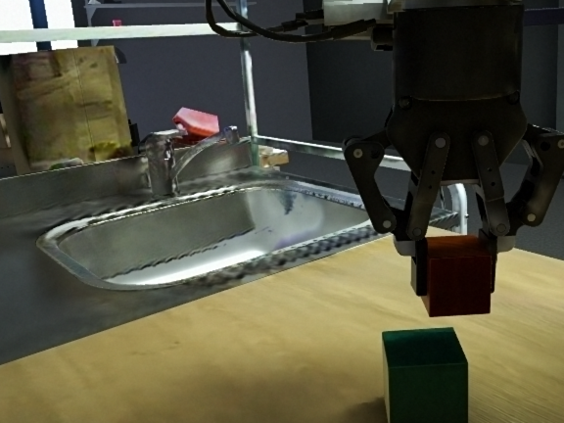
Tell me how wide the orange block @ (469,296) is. 1.6 in
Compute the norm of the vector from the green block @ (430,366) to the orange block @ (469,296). 2.0 in
